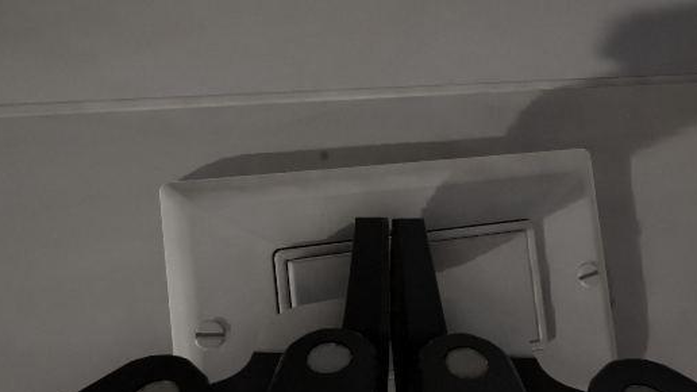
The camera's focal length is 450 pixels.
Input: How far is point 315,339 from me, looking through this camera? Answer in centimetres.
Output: Around 5.7 cm
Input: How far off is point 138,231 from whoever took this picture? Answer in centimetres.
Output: Around 10.7 cm
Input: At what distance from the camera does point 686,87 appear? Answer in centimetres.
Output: Around 13.5 cm
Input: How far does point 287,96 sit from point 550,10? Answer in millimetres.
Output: Around 63 mm
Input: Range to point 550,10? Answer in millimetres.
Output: Around 81 mm
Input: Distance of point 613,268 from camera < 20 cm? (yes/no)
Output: Yes
